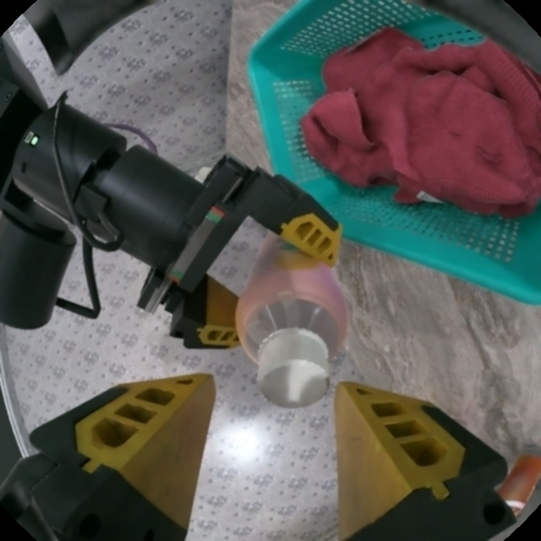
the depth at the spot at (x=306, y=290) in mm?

115

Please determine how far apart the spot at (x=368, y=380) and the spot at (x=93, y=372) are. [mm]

718

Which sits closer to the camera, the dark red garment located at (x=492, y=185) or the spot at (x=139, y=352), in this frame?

dark red garment located at (x=492, y=185)

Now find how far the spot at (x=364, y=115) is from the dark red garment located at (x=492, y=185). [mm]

165

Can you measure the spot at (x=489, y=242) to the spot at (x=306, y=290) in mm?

170

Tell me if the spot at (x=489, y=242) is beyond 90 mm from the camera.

yes

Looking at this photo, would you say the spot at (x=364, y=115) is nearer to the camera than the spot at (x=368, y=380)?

yes

